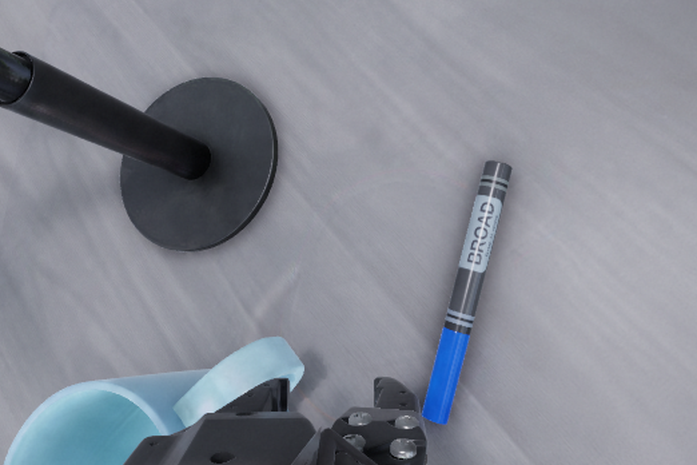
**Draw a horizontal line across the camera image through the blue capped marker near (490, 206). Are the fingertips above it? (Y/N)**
N.

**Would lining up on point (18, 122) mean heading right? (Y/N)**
N

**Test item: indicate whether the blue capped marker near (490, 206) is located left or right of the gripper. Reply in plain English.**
From what I can see, right.

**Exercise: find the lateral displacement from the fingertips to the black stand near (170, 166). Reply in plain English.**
Close to 10.6 centimetres to the left.

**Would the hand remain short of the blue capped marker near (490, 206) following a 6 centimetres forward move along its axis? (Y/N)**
Y

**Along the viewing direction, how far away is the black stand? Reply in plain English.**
I'd estimate 34.1 centimetres.

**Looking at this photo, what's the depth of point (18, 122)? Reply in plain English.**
Around 44.8 centimetres.

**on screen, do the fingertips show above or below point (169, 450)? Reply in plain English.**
The fingertips appear above point (169, 450) in the image.

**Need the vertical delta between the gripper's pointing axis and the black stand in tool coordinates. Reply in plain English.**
Target offset 7.4 centimetres up.

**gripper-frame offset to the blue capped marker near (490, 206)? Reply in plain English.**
Move the gripper 7.8 centimetres to the right, 5.4 centimetres up and 9.8 centimetres forward.

